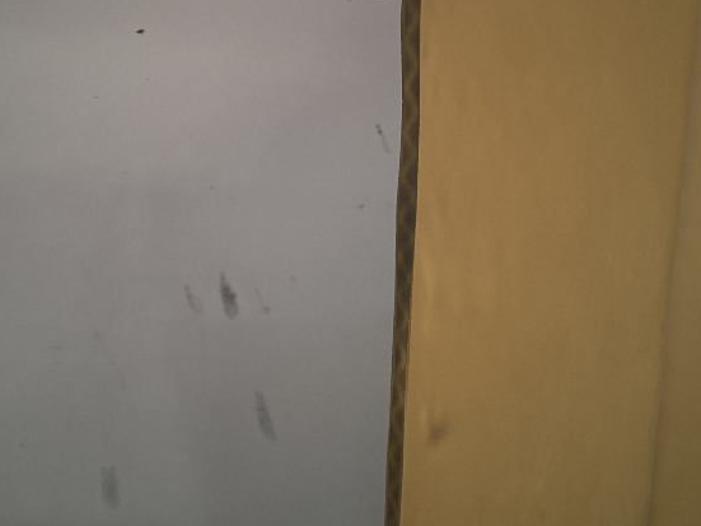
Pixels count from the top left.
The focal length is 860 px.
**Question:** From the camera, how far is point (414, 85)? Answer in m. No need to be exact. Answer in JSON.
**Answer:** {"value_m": 0.07}

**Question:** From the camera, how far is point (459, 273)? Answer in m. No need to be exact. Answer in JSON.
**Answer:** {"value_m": 0.07}

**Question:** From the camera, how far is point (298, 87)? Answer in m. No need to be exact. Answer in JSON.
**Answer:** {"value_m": 0.30}

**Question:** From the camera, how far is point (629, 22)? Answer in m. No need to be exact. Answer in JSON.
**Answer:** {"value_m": 0.08}

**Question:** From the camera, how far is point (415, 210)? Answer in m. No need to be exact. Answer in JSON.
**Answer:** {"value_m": 0.07}

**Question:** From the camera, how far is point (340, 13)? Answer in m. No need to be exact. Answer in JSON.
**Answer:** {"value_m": 0.33}

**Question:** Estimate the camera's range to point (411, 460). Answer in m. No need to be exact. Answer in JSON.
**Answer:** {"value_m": 0.07}

